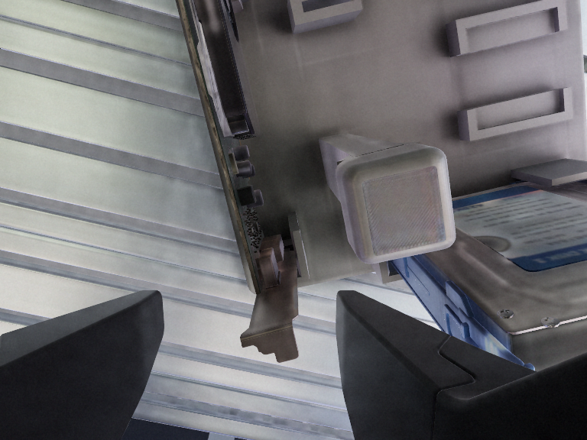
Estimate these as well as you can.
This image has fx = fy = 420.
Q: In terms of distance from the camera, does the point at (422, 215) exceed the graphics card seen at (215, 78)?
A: No
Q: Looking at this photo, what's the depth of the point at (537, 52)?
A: That's 24.2 cm.
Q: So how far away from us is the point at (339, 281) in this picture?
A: 28.0 cm from the camera.
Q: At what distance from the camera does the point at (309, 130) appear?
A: Roughly 24.8 cm.
